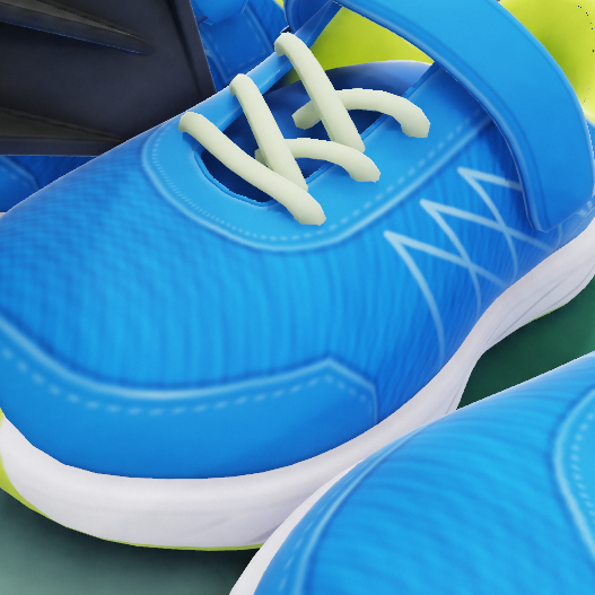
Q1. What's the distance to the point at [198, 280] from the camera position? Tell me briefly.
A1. The depth is 103 mm.

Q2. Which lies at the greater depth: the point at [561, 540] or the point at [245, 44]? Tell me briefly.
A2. The more distant is the point at [245, 44].

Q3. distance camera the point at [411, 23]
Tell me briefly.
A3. It's roughly 110 mm from the lens.

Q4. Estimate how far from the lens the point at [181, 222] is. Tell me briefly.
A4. Roughly 108 mm.

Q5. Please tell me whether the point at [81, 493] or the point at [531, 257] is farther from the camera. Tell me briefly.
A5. the point at [531, 257]

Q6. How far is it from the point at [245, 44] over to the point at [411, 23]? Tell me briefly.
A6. Around 57 mm.

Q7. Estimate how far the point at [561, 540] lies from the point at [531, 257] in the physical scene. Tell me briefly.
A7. I get 73 mm.

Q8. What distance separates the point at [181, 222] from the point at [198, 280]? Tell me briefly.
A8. Just about 11 mm.

